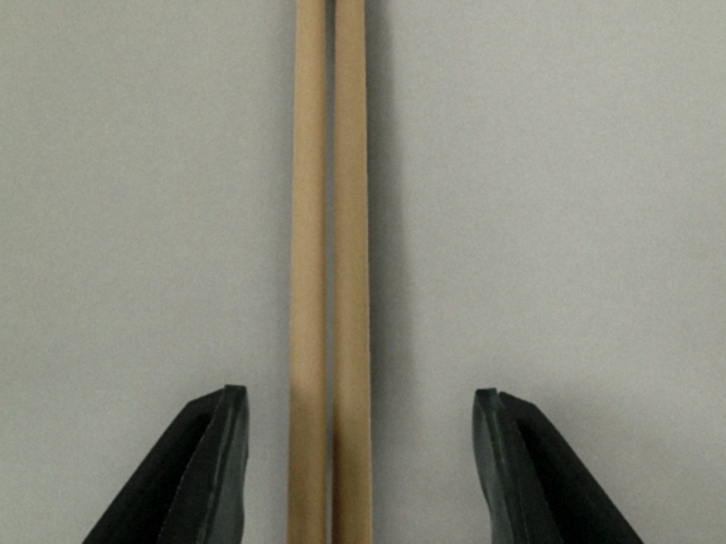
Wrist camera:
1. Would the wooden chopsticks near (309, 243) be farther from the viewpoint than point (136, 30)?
no
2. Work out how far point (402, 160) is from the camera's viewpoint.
6.3 inches from the camera.
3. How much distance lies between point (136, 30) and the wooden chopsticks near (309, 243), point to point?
It's about 2.2 inches.
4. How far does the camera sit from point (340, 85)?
Close to 6.0 inches.
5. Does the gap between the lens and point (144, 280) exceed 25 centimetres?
no
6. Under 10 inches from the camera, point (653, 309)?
yes
